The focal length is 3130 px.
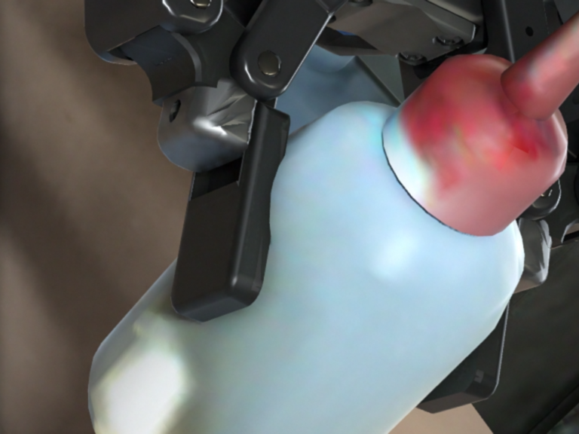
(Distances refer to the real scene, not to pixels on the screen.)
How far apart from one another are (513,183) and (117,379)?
3.64 inches

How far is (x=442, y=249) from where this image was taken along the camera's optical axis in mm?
568

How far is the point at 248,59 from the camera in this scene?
1.894 ft

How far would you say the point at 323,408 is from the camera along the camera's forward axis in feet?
1.911

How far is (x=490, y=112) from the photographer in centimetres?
55.9

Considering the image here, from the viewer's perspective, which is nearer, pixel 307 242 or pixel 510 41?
pixel 307 242

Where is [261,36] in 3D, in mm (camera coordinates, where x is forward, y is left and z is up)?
(580, 5, 33)

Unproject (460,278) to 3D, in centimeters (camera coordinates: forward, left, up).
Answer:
(57.0, -3.1, -1.1)

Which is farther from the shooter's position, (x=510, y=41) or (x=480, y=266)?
(x=510, y=41)

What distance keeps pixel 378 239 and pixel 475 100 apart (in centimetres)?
3.1

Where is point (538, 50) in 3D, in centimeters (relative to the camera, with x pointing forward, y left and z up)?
(55.9, -4.5, 3.0)

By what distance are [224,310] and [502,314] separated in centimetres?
6.0

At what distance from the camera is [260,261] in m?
0.570

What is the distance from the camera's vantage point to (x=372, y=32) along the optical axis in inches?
24.48

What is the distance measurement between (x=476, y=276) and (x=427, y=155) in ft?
0.086

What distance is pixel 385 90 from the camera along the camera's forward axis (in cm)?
187.0

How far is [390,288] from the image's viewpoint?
565mm

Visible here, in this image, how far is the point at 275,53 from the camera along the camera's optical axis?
1.906ft

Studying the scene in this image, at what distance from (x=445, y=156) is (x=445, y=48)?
0.064m

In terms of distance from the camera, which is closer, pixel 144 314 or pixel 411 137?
pixel 411 137

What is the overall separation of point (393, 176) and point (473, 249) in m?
0.020
